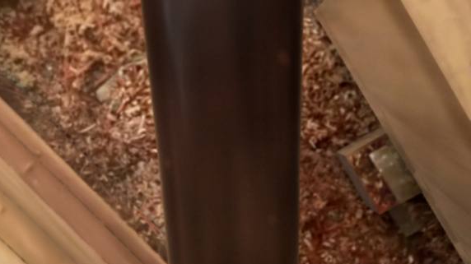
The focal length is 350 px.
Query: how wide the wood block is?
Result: 0.061 m.
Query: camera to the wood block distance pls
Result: 0.377 m.
